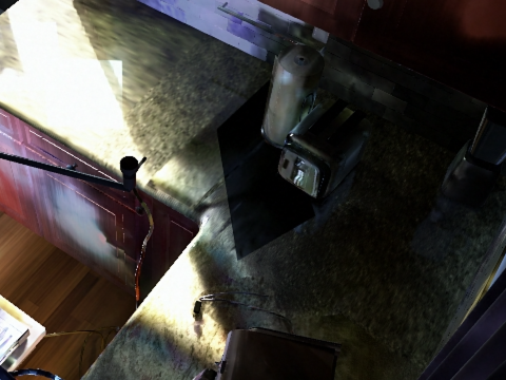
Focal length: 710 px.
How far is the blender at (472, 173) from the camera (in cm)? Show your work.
Actual size ≈ 13.0 cm
Edges: (451, 162), (494, 186)
Size in the image = √((494 − 451)² + (186 − 162)²) = 49 px
Distance from the camera = focal length × actual size / size in the image = 710 × 13.0 / 49 = 188.4 cm
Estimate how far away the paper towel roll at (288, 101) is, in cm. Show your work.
Actual size ≈ 29.2 cm
Edges: (277, 143), (304, 45)
Size in the image = √((304 − 277)² + (143 − 45)²) = 102 px
Distance from the camera = focal length × actual size / size in the image = 710 × 29.2 / 102 = 203.3 cm
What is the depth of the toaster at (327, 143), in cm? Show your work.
Actual size ≈ 26.6 cm
Edges: (290, 185), (358, 109)
Size in the image = √((358 − 290)² + (185 − 109)²) = 102 px
Distance from the camera = focal length × actual size / size in the image = 710 × 26.6 / 102 = 185.2 cm
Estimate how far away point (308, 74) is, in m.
1.80
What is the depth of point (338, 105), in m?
1.89
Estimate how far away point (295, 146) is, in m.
1.82
